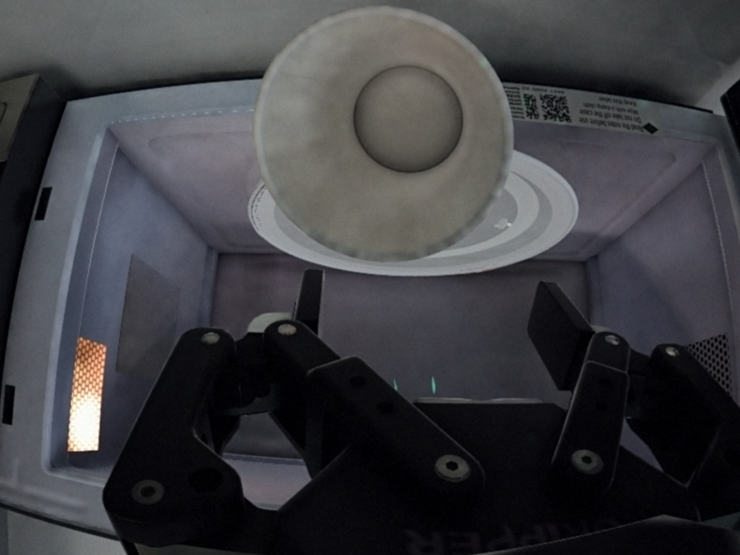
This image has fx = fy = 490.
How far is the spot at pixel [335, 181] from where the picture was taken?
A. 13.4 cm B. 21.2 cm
B
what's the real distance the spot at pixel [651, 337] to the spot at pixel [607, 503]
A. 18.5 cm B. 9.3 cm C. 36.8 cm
C
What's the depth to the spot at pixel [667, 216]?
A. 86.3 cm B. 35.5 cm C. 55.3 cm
B
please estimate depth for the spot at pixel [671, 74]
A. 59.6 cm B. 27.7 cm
B
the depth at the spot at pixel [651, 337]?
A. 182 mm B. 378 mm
B
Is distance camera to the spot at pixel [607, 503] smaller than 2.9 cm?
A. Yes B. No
B
